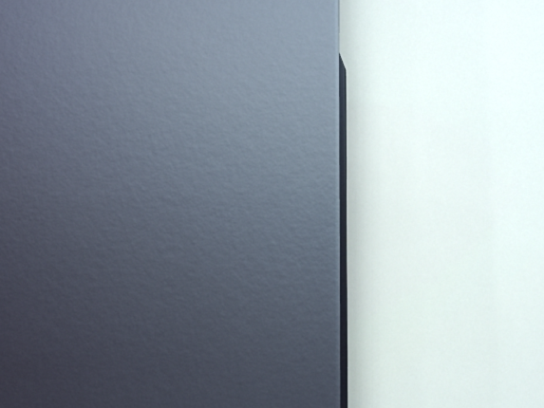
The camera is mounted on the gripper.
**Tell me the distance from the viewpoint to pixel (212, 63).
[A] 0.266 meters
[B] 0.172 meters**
[B] 0.172 meters

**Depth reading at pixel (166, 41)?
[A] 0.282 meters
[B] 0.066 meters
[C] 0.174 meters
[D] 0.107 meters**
[C] 0.174 meters

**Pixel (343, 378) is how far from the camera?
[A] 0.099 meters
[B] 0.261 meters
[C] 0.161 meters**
[C] 0.161 meters

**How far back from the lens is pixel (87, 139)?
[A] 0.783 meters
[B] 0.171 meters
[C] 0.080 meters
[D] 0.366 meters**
[B] 0.171 meters

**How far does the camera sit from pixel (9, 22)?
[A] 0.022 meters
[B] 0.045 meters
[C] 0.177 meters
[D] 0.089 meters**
[C] 0.177 meters

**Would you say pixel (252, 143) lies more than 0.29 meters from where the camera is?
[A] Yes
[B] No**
[B] No

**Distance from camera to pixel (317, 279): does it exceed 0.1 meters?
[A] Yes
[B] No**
[A] Yes

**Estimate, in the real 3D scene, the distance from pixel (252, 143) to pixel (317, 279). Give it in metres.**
0.024 meters.

